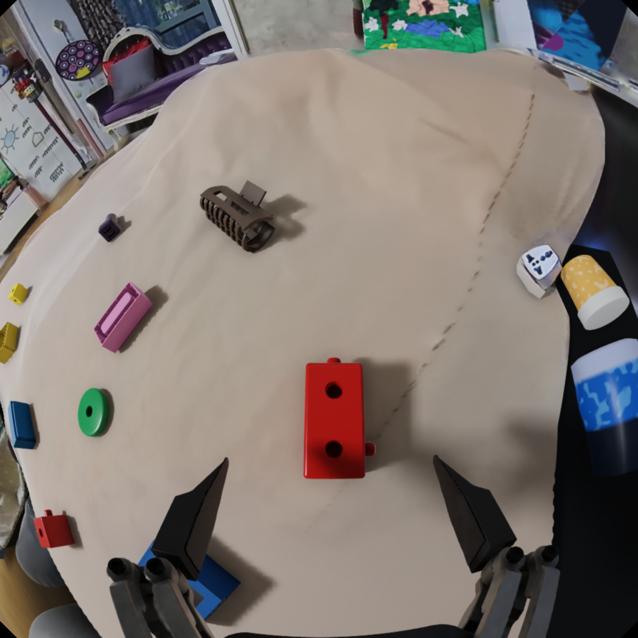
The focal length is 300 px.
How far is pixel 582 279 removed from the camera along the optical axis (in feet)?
0.756

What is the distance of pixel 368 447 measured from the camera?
0.171m

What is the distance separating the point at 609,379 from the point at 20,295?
96.0 centimetres

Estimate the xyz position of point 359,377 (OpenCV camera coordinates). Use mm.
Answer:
(24, 35, 178)

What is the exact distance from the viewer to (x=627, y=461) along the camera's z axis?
0.132m

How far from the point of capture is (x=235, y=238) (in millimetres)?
278

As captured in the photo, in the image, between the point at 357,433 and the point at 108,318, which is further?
the point at 108,318

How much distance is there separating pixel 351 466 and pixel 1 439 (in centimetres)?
72.1

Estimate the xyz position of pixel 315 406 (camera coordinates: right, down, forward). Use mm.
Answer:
(-2, 51, 171)

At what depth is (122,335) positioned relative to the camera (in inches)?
9.78

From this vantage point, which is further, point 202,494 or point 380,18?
point 380,18

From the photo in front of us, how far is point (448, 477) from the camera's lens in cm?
10.8

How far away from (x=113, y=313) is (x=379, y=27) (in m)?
0.648

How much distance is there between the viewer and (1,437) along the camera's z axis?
34.0 cm

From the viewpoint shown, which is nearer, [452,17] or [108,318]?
[108,318]

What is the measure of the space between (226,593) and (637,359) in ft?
1.172

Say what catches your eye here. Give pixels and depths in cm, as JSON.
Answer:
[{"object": "green disc", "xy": [95, 413], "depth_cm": 22.0}, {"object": "red rectangular block", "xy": [340, 400], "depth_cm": 17.2}, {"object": "pink toy brick", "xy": [124, 316], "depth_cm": 24.2}, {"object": "white travel plug adapter", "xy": [530, 265], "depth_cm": 23.9}]

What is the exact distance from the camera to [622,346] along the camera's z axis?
16.0 cm
